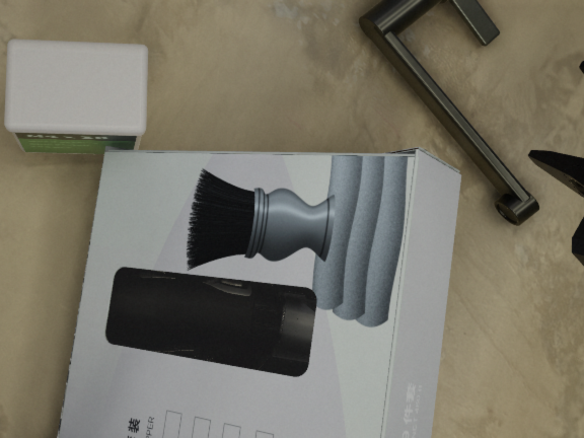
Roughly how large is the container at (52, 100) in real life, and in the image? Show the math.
True size ≈ 8.4 cm
Opposite edges: (6, 85), (146, 90)
Size in the image = sqrt((146 - 6)^2 + (90 - 85)^2) = 140 px
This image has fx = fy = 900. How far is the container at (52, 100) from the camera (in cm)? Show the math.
Depth = focal length * true size / size in the image = 900 * 8.4 / 140 = 54.0 cm
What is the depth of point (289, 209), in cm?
49.9
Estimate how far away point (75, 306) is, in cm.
63.4
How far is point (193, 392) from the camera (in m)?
0.514
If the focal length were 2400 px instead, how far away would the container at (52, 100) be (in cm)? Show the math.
Depth = focal length * true size / size in the image = 2400 * 8.4 / 140 = 144.0 cm
